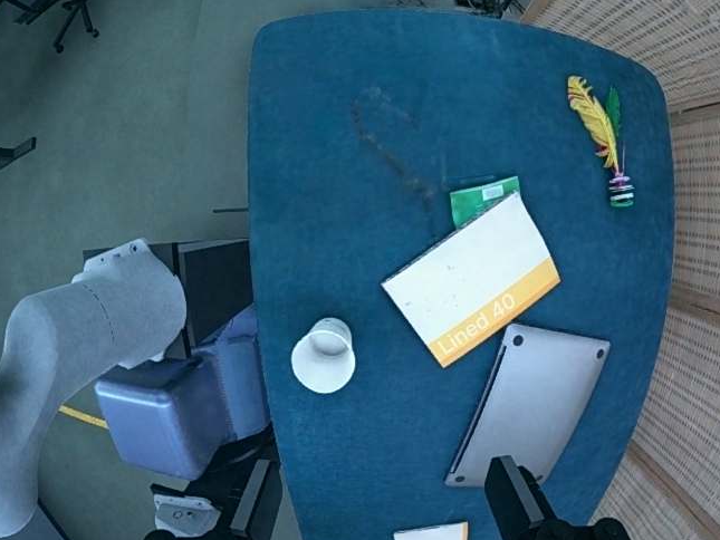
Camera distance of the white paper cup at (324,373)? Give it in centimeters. 37.4 centimeters
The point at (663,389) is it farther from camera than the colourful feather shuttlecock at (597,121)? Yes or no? yes
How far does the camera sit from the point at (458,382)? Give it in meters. 0.422 meters
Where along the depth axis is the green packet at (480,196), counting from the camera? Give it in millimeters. 371 millimeters
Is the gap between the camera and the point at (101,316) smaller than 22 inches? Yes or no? yes
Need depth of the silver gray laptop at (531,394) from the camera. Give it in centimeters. 40.6 centimeters
